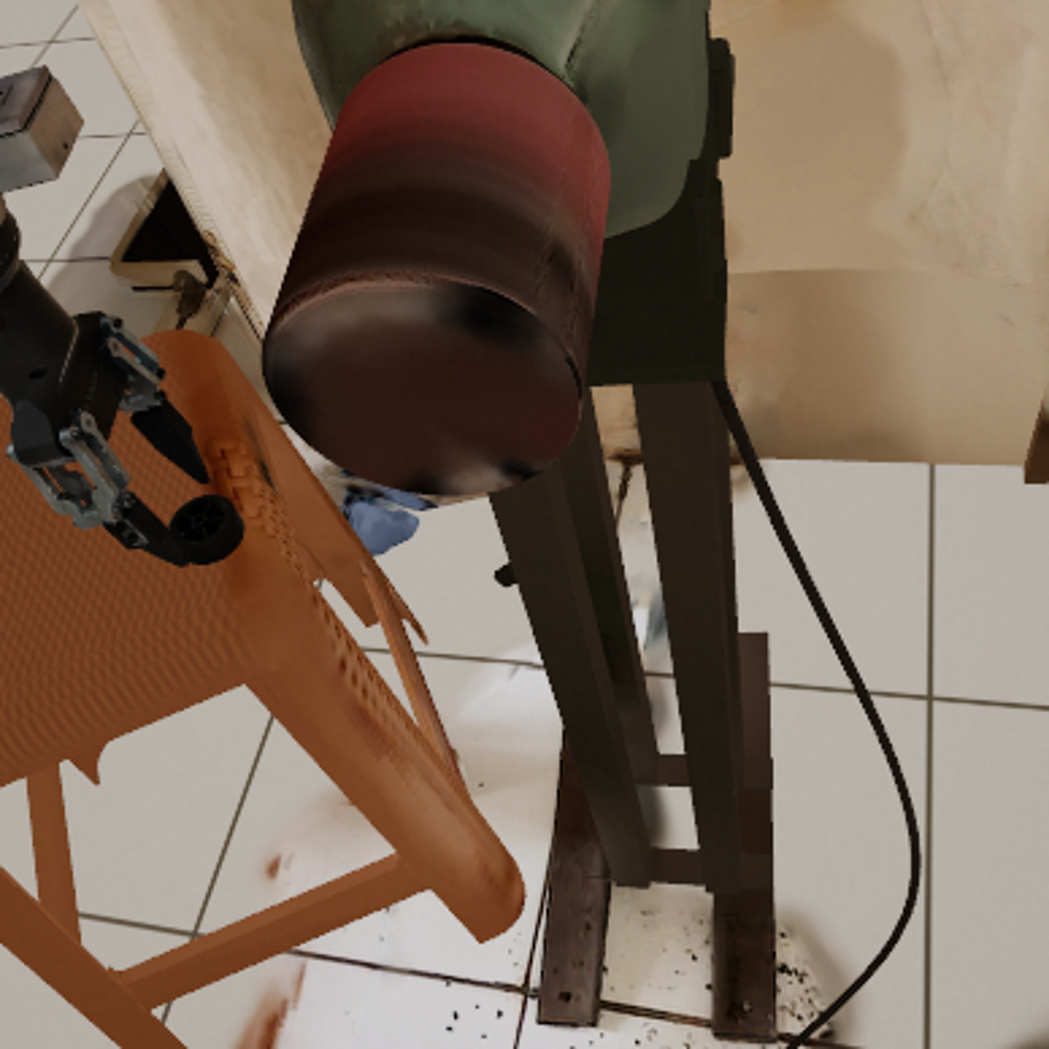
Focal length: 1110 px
how wide is the dark red cylinder, more than 150 millimeters?
(A) Yes
(B) No
Answer:
(B) No
Can you estimate how far the small black wheel at pixel 193,531 is from the black power cord at pixel 736,423?
(A) 318 millimeters
(B) 574 millimeters
Answer:
(A) 318 millimeters
For the black power cord and the small black wheel, which is farther from the camera?
(A) the black power cord
(B) the small black wheel
Answer:
(B) the small black wheel
